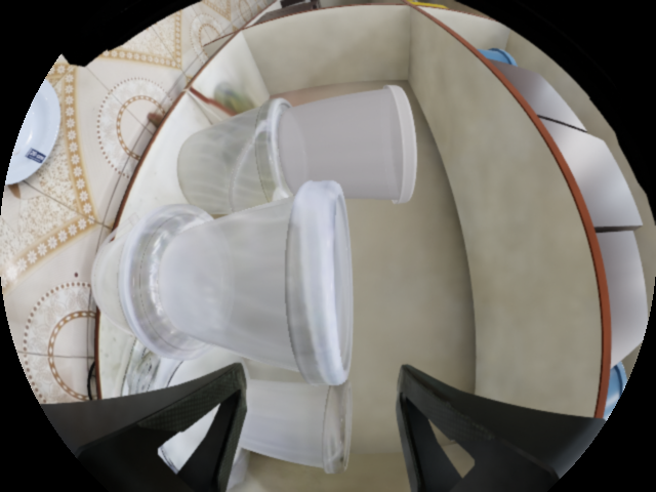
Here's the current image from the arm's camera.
Q1. Estimate the distance from the camera to the point at [470, 88]. Answer in inches.
A1. Approximately 12.2 inches

Q2. Which is the closer of the two, the point at [446, 152] or the point at [511, 249]?
A2. The point at [511, 249]

Q3. The point at [513, 325] — depth in inches?
A3. Approximately 10.5 inches

